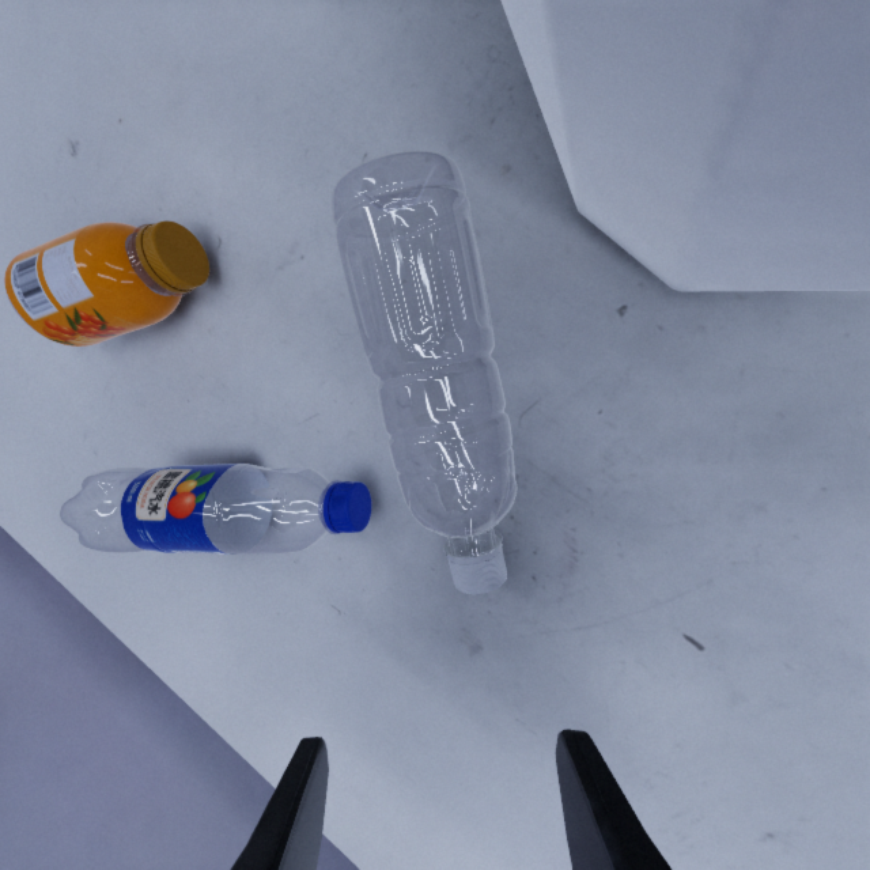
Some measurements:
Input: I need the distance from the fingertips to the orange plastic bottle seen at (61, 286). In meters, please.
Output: ~0.318 metres
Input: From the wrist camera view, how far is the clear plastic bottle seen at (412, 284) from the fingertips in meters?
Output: ~0.167 metres
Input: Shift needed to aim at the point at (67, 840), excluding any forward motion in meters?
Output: Left 0.273 metres / down 0.246 metres
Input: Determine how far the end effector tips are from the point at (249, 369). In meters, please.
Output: ~0.265 metres
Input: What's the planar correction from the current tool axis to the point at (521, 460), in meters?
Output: Right 0.047 metres / up 0.043 metres
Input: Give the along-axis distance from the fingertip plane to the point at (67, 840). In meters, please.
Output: ~0.149 metres
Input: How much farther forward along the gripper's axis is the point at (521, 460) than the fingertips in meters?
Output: ~0.148 metres
